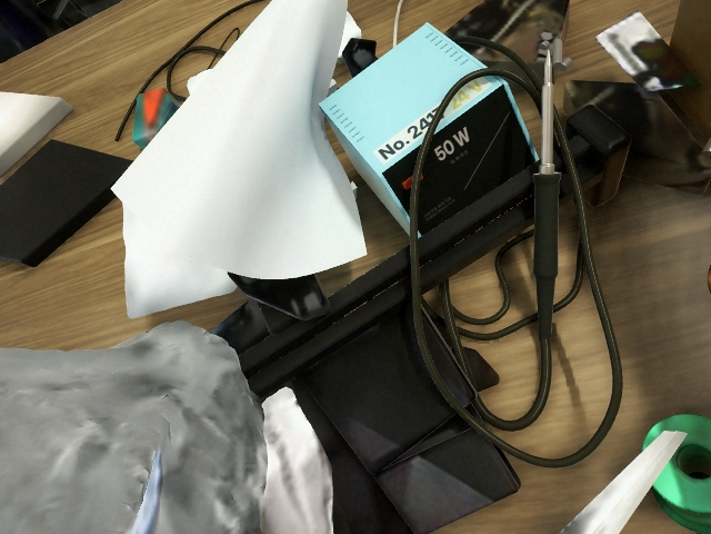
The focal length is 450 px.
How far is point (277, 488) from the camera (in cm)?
28.8
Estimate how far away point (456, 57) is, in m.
0.338
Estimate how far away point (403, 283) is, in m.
0.322
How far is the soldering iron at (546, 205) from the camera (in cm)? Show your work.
Physical span ≈ 18.7 cm
Edge pixels: (546, 52), (546, 339)
Span in pixels = 339 - 52 = 287 px
Depth = focal length × physical span / span in pixels = 450 × 18.7 / 287 = 29.3 cm
